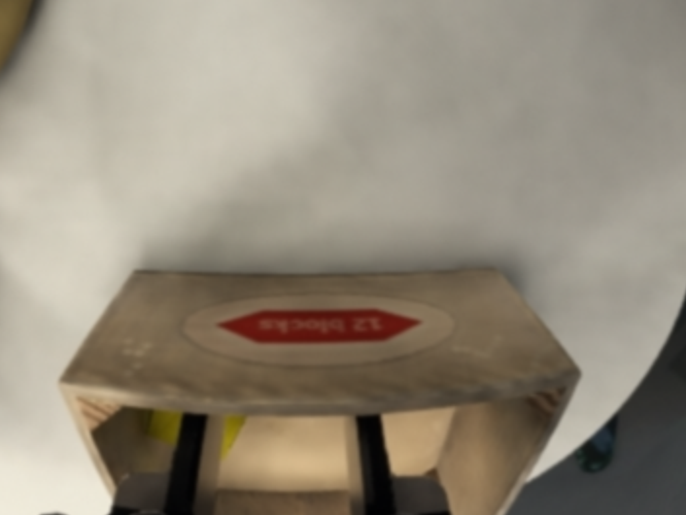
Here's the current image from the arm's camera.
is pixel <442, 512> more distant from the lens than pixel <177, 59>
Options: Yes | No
No
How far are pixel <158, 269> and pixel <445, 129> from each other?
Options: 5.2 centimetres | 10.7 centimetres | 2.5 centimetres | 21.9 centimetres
10.7 centimetres
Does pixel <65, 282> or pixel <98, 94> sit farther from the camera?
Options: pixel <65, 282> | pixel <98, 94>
pixel <65, 282>
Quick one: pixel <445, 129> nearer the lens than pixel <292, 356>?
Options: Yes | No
No
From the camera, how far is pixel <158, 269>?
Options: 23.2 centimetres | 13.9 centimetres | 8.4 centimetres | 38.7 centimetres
13.9 centimetres
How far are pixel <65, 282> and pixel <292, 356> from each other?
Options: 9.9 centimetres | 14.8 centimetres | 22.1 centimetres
9.9 centimetres
